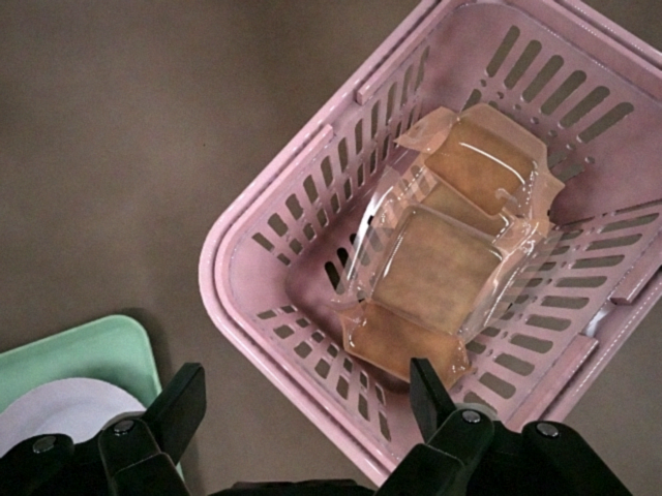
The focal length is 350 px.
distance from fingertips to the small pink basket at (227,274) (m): 0.08
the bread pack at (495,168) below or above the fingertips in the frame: above
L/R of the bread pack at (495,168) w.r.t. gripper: right
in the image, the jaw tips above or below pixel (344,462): above
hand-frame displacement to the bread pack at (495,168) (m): right: 0.13, up: 0.10, forward: 0.10
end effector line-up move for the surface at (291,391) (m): left: 0.01, down: 0.02
